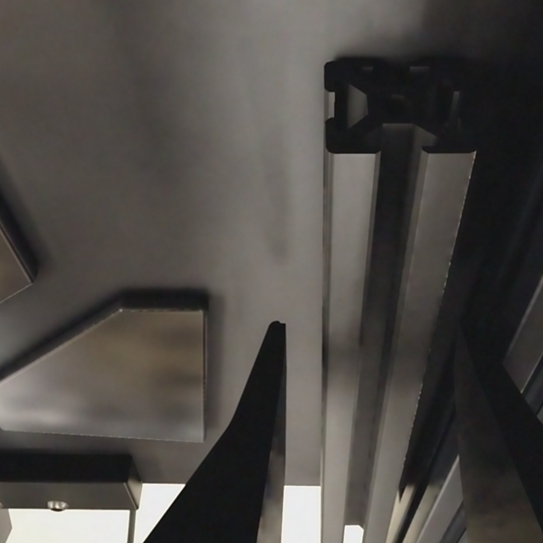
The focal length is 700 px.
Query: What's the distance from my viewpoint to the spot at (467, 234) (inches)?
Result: 5.1 inches or so.
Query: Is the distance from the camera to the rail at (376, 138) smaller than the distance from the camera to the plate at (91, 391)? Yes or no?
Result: Yes
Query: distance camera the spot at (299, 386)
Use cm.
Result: Roughly 17.9 centimeters from the viewpoint.
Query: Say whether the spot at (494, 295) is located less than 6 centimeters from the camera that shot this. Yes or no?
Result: No
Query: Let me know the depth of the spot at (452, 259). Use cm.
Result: I'd estimate 13.7 centimeters.
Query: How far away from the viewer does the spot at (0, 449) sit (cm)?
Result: Approximately 21.4 centimeters.
